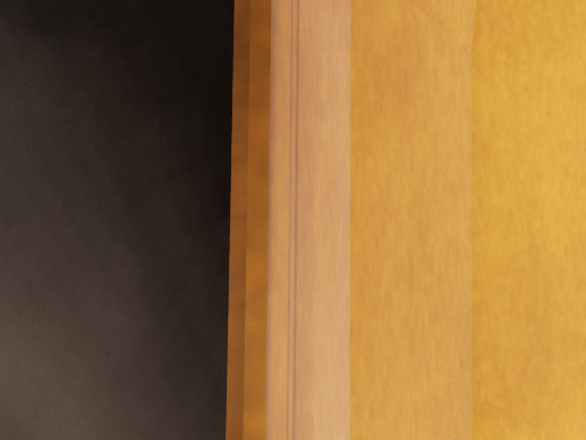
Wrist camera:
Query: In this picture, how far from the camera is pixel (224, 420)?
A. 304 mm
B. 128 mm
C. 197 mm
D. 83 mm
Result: A
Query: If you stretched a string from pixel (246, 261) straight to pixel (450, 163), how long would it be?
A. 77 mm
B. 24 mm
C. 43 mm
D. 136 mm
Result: D
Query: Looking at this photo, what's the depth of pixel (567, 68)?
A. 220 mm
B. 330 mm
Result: B
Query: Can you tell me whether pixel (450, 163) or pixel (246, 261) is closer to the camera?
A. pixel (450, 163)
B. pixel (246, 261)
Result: B
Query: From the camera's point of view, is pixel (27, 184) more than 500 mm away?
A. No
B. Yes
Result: A
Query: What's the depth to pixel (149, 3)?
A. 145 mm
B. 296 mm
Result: B
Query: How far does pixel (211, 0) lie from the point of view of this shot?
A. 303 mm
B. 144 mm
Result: A
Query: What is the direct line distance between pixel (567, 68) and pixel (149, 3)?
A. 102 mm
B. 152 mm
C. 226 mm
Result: A
